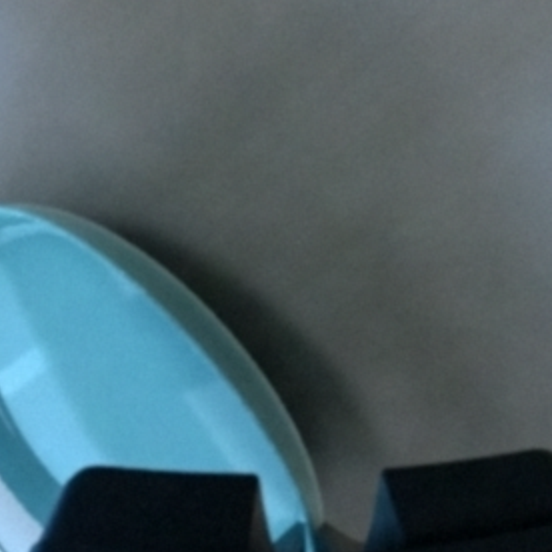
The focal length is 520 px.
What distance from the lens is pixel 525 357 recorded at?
0.13 metres

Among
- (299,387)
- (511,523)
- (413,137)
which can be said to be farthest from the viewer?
(299,387)

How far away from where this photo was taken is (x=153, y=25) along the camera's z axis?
0.13 metres

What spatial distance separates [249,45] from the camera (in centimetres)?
12.0

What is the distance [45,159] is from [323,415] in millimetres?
128

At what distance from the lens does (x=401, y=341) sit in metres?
0.14

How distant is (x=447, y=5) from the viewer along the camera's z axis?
97mm

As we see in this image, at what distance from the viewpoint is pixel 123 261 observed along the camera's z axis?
12.3 centimetres

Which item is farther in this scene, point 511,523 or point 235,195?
point 235,195

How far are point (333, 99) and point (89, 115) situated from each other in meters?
0.08

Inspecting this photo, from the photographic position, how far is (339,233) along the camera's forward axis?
0.434 ft

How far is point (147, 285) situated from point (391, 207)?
62 mm

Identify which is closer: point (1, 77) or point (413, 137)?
point (413, 137)

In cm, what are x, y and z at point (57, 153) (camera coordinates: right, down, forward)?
(-7.6, -4.0, 16.4)

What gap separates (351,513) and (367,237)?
112 mm

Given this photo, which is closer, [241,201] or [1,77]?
[241,201]

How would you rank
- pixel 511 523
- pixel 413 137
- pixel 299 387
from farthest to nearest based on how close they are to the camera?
pixel 299 387 → pixel 413 137 → pixel 511 523

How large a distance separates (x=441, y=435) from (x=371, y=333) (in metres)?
0.04

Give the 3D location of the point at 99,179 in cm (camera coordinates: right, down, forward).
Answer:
(-5.8, -3.0, 16.0)

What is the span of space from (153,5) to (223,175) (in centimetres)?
5.2

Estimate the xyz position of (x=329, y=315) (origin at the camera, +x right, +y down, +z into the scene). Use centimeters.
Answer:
(1.5, 1.1, 14.5)

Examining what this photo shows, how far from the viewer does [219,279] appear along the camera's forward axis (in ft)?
0.51

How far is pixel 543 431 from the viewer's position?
0.436 feet
